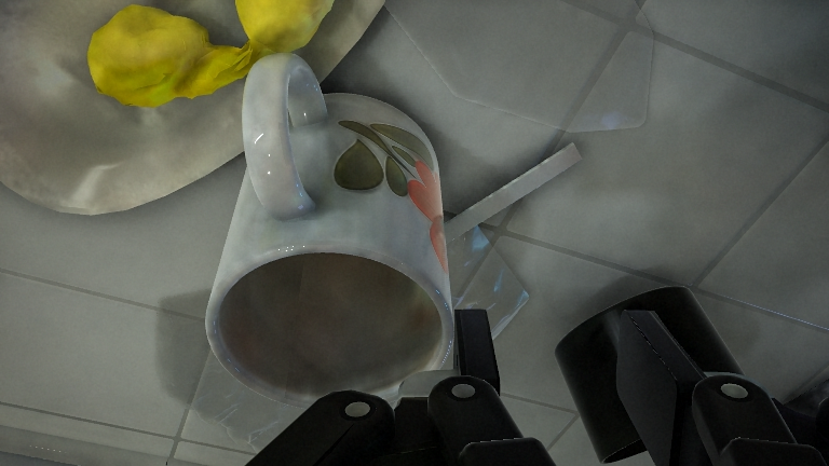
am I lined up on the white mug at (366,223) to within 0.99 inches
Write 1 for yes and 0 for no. 0
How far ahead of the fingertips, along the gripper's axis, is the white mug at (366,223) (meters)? 0.062 meters in the pointing direction.
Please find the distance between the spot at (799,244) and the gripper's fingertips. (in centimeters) Close to 24.3 centimeters.
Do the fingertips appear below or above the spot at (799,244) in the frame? The fingertips appear below the spot at (799,244) in the frame.
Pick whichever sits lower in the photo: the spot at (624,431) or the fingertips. In the photo, the spot at (624,431) appears lower than the fingertips.
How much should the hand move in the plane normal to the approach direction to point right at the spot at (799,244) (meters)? The in-plane displacement from the gripper axis to the spot at (799,244) amounts to 0.158 meters to the right and 0.032 meters down.
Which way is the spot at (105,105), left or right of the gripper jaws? I'm going with left.
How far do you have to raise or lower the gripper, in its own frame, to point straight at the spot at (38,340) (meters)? The up/down offset of the spot at (38,340) from the tool axis, in the tool frame, is 0.090 meters down.
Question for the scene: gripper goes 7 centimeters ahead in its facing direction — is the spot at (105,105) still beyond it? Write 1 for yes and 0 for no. 1
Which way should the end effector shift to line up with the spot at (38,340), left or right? Left for the spot at (38,340).
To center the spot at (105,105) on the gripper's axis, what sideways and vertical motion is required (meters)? Move the gripper 0.159 meters to the left and 0.041 meters up.
